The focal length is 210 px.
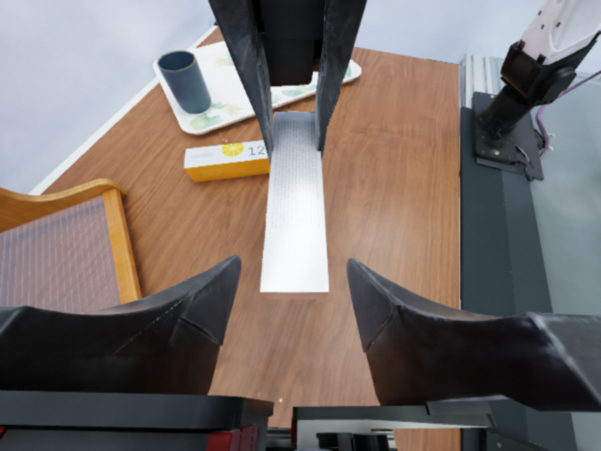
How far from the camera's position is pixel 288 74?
0.598ft

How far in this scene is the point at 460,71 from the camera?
1.827 feet

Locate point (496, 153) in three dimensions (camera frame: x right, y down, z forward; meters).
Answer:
(0.362, -0.133, 0.382)

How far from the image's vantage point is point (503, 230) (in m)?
0.33

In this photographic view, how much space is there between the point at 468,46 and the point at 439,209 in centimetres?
53.7

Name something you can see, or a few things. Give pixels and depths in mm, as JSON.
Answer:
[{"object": "dark cup", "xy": [194, 99], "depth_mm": 415}, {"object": "silver toothpaste box", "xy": [302, 179], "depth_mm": 162}]

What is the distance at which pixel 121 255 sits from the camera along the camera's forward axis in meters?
0.28

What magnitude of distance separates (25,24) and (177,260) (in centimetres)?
43.9

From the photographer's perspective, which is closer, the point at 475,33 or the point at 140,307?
the point at 140,307

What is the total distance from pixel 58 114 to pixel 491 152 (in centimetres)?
80.9

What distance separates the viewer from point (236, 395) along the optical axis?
0.790 feet

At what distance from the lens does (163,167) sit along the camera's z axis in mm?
388

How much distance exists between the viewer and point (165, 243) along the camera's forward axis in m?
0.32

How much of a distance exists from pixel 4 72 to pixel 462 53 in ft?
3.15

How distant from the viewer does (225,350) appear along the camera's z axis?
260mm

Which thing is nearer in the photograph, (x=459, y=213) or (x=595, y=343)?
(x=595, y=343)

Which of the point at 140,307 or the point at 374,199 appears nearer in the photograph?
the point at 140,307

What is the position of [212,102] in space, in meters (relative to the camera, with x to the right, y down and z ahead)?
(-0.198, -0.277, 0.466)
